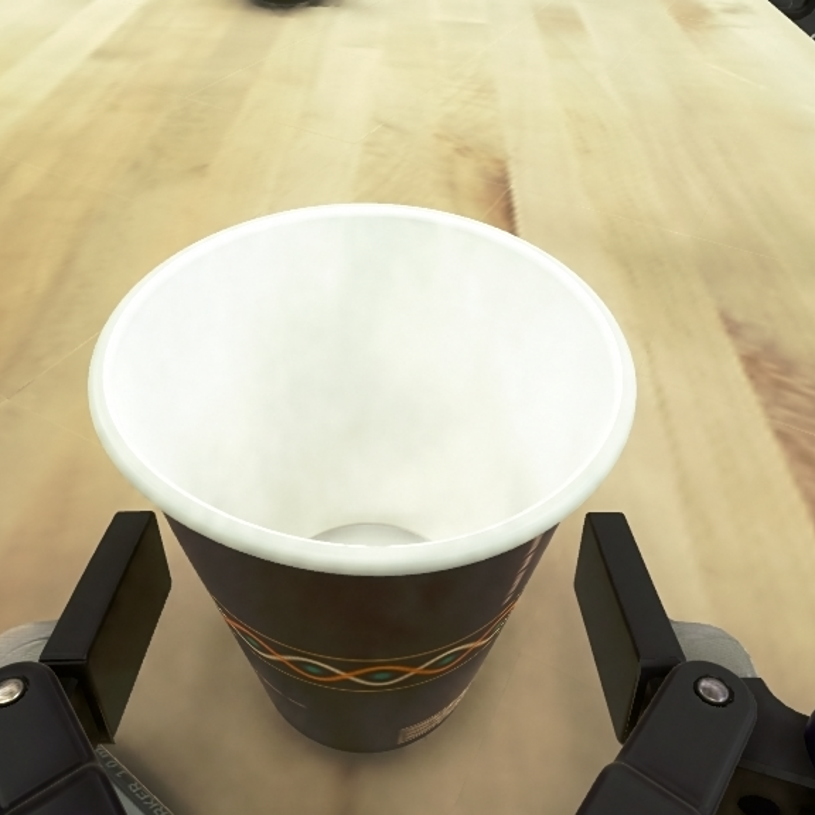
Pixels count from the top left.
(1) how far forward must the claw go to be level with pixel (x=425, y=340)
In millimetres, please. Tell me briefly.
Solution: 28 millimeters in the pointing direction.
(2) camera image wise should i go up or down to be aiming at pixel (x=222, y=328)
Tell me briefly.
Solution: Up, as the camera sees it.
(3) Which way, and how far, should the hand shift sideways to be centered on pixel (x=425, y=340) (millimetres)? Tell me briefly.
Solution: About 12 millimeters to the right.
(4) Give the along-axis distance from the fingertip plane to pixel (x=222, y=328). In millimetres, please. Tell me briefly.
Solution: Roughly 13 millimeters ahead of the tips.
(5) how far sideways is pixel (x=222, y=328) from the tool tip
In millimetres, please. Tell me briefly.
Solution: About 31 millimeters to the left, I think.
